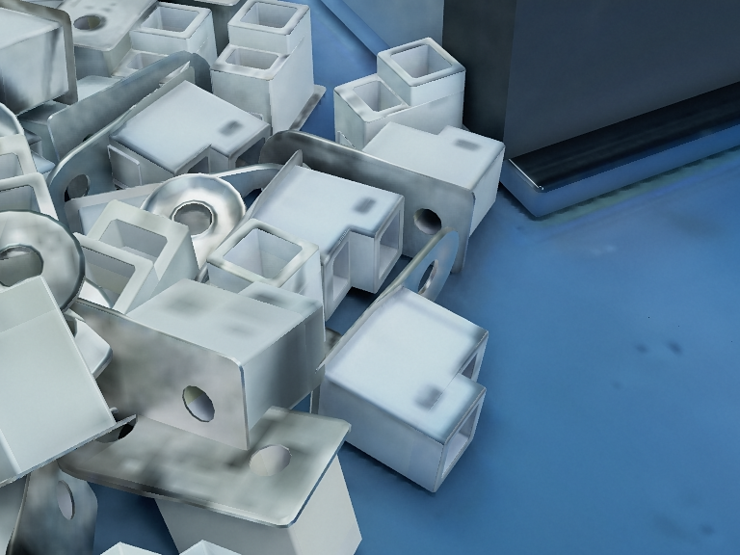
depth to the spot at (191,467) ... 14.7 centimetres
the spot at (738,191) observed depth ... 22.5 centimetres
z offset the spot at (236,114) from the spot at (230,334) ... 6.5 centimetres
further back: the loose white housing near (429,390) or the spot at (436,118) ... the spot at (436,118)
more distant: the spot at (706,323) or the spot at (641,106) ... the spot at (641,106)
